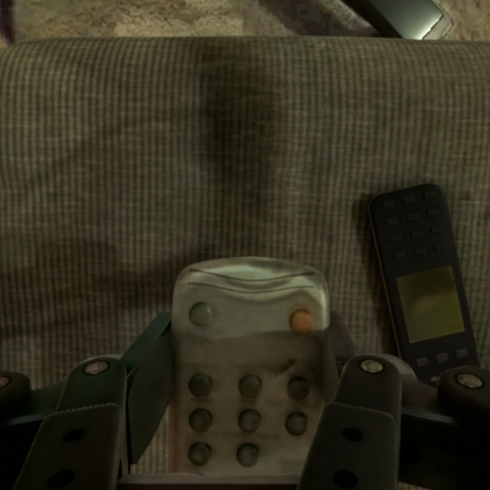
Need to know: does aligning with the long black remote control near (423, 315) require a leftward move of the jaws?
Nope.

how far forward along the tool axis is the long black remote control near (423, 315) relative to the finger tips
Reply in plain English.
In the pointing direction, the distance still to close between the jaws and the long black remote control near (423, 315) is 13.9 cm.

